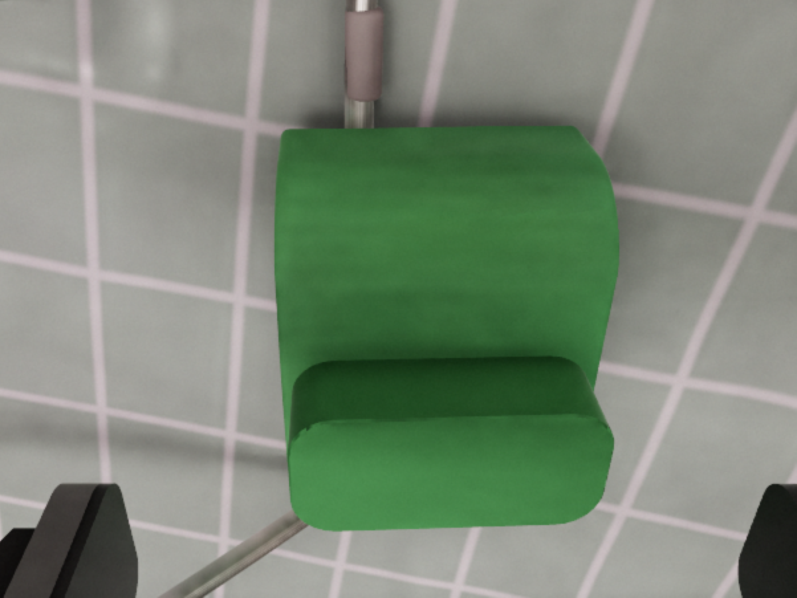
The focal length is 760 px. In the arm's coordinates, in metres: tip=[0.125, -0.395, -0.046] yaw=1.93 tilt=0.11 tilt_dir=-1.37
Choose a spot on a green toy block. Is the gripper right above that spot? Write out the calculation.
Green toy block: at (387, 373)
Where the gripper would land: (445, 327)
Offset right in the image ~ -0.011 m
Offset up in the image ~ -0.007 m
Image right, in the arm's axes = (cos(yaw), sin(yaw)) = (cos(1.93), sin(1.93)) = (-0.352, 0.936)
Image up, in the arm's axes = (-sin(yaw), cos(yaw)) = (-0.936, -0.352)
Move = offset right * image right + offset up * image up = -0.011 * (-0.352, 0.936) + (-0.007) * (-0.936, -0.352) = (0.010, -0.008) m
Target = tip + move = (0.125, -0.395) + (0.010, -0.008) = (0.135, -0.403) m
Distance to move = sqrt(0.010**2 + (-0.008)**2) = 0.013 m
Lined up (within 0.02 m)? 0.013 < 0.02, so yes
